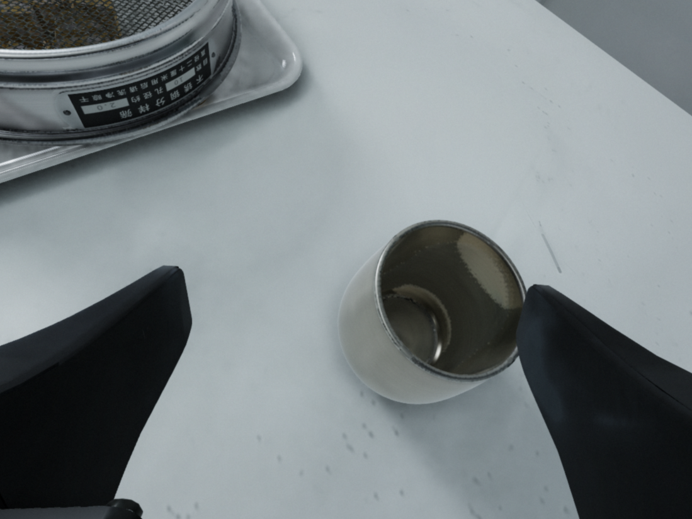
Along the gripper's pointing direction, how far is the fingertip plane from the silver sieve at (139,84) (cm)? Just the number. 11.7
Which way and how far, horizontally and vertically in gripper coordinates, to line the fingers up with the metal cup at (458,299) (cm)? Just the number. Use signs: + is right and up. (5.1, -4.5)
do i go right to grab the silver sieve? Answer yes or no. No
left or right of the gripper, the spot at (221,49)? left
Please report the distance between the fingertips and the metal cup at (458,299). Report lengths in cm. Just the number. 10.5
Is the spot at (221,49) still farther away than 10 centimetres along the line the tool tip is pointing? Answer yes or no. Yes
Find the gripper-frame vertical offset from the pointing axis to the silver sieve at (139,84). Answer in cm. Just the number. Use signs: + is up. 5.8
